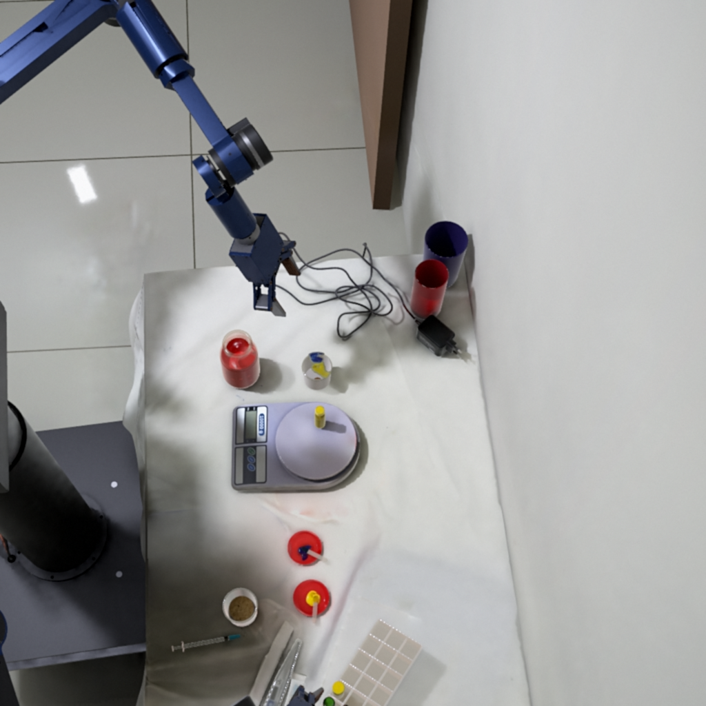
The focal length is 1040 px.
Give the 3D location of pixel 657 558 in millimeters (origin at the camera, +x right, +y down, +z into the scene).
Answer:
(306, 206, 1047)

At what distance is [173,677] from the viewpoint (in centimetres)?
170.8

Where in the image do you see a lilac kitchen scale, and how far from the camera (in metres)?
(289,431), 1.850 metres

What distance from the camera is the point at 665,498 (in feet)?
3.316

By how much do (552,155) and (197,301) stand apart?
876 millimetres

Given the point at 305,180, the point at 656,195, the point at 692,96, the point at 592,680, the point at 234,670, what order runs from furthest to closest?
the point at 305,180 > the point at 234,670 > the point at 592,680 > the point at 656,195 > the point at 692,96

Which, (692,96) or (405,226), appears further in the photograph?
(405,226)

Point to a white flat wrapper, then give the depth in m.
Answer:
[254,694], 1.697 m

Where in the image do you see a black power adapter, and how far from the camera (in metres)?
[432, 329], 1.935 metres

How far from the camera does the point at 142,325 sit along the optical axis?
6.988ft

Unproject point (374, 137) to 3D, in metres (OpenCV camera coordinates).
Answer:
(0.058, -0.575, 2.780)

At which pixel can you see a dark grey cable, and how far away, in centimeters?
(358,286), 197.8 centimeters

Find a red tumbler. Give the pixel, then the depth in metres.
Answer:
(435, 280), 1.956 metres

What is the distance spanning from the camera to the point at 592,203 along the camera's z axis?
3.871 ft

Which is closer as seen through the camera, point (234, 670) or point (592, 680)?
point (592, 680)

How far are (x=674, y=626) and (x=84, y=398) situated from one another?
2005 mm

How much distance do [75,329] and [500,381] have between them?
4.749ft

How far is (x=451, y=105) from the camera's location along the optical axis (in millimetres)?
2067

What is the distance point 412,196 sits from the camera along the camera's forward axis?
9.062 feet

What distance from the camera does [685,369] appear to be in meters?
0.936

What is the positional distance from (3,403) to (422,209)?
135.6 cm

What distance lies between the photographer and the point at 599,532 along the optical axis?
1244 millimetres
